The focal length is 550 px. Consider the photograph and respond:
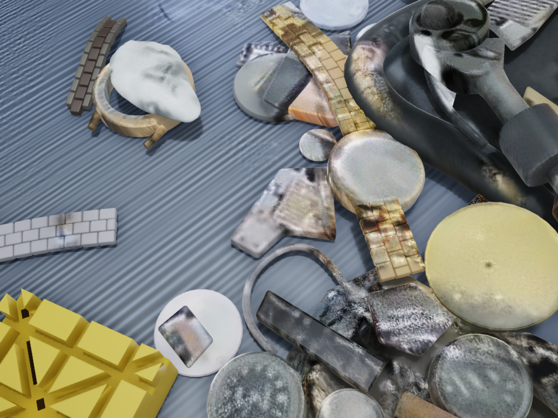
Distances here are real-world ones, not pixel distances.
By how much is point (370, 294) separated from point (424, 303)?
0.60 inches

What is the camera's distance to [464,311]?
0.514 ft

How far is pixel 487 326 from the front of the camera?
0.503 ft

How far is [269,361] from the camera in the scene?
0.514 ft

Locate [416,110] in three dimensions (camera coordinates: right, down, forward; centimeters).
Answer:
(4.7, -3.4, 18.9)

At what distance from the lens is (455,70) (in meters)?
0.178

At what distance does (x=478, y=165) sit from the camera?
178 mm

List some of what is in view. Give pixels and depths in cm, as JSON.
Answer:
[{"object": "ratchet wrench", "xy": [461, 38], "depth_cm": 17.9}, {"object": "pale yellow round disc", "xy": [464, 255], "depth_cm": 16.4}, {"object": "flat grey disc", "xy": [244, 91], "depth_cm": 21.1}, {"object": "gold metal watch", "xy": [364, 180], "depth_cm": 18.0}]

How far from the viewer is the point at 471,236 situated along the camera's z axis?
0.166 meters

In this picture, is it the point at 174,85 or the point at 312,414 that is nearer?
the point at 312,414

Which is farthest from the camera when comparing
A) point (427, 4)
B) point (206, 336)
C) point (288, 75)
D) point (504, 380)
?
point (288, 75)

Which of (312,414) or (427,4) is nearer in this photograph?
(312,414)

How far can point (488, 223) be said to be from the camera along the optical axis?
167mm

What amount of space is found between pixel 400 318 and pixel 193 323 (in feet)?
0.202

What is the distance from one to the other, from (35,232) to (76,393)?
0.061m

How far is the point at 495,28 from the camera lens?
0.198 m

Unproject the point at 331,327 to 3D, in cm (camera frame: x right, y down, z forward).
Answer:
(1.5, 3.4, 15.8)
